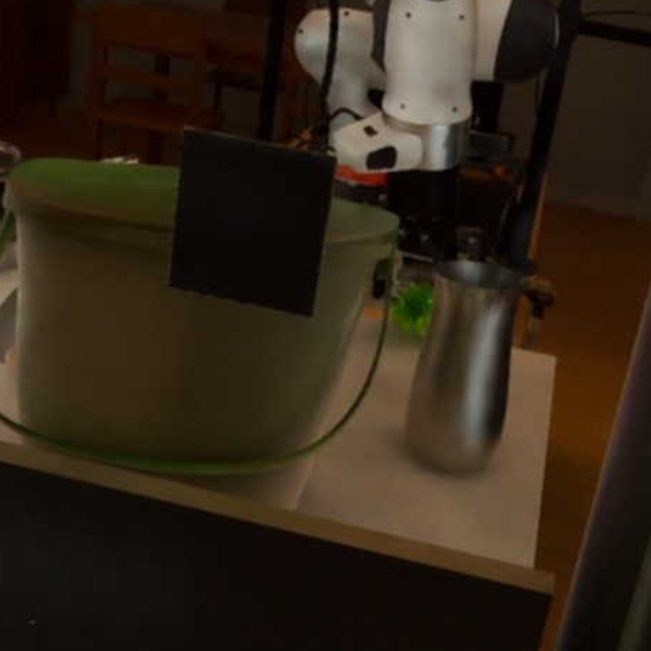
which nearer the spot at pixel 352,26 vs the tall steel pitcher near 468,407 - the tall steel pitcher near 468,407
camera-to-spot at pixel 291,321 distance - 70 cm
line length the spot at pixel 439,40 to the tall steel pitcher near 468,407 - 34 cm
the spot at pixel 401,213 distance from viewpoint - 113 cm
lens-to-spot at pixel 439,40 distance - 103 cm
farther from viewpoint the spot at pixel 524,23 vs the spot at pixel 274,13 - the spot at pixel 274,13
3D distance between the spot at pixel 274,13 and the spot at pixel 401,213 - 121 cm
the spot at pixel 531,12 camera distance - 110 cm
